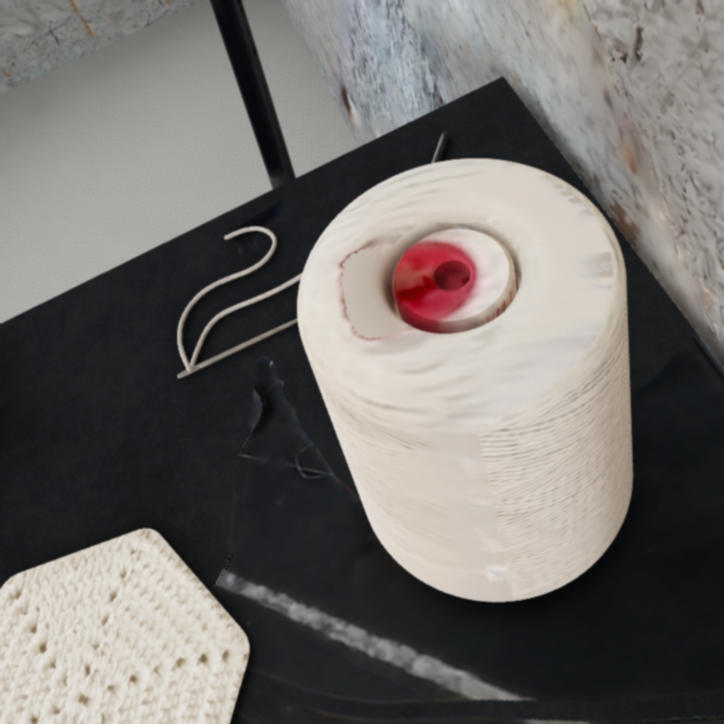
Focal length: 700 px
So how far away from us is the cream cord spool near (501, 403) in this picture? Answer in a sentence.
The estimated depth of the cream cord spool near (501, 403) from the camera is 184mm.
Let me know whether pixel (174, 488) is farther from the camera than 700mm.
no
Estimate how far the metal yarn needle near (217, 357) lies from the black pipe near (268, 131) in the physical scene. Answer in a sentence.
From the black pipe near (268, 131) to the metal yarn needle near (217, 357) it is 302mm.
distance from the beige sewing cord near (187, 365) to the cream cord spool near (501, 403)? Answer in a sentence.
The cream cord spool near (501, 403) lies at a distance from the beige sewing cord near (187, 365) of about 278mm.
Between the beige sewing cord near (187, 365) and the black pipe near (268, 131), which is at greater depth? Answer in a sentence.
Of the pair the beige sewing cord near (187, 365) and the black pipe near (268, 131), the one farther out is the black pipe.
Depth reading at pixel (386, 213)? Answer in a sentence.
The distance from the camera to pixel (386, 213) comes out to 223mm.
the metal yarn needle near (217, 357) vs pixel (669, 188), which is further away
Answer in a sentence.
Comparing pixel (669, 188) and the metal yarn needle near (217, 357), the more distant object is the metal yarn needle near (217, 357).
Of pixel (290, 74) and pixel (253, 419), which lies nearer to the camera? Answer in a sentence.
Comparing how far pixel (290, 74) and pixel (253, 419) are from the camera, the nearer is pixel (253, 419).
